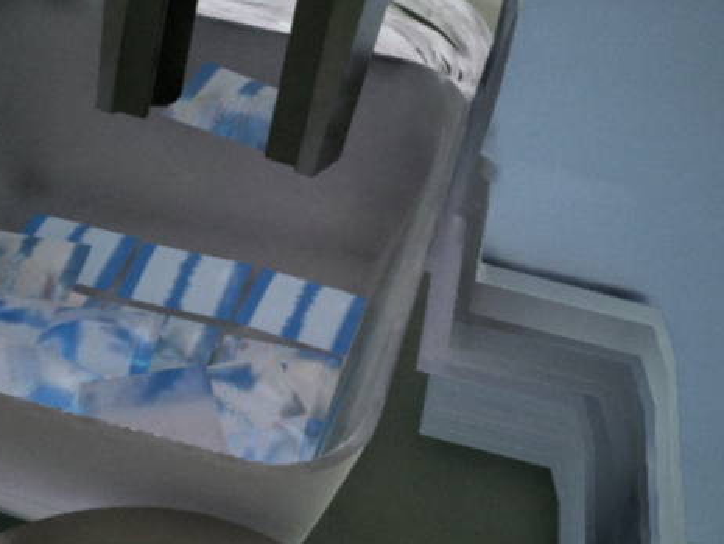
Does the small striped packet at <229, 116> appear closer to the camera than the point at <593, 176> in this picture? no
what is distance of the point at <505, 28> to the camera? 0.309 m
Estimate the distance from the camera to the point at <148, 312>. 0.309 m
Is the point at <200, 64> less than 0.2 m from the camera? no
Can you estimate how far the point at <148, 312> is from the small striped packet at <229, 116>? 0.062 m
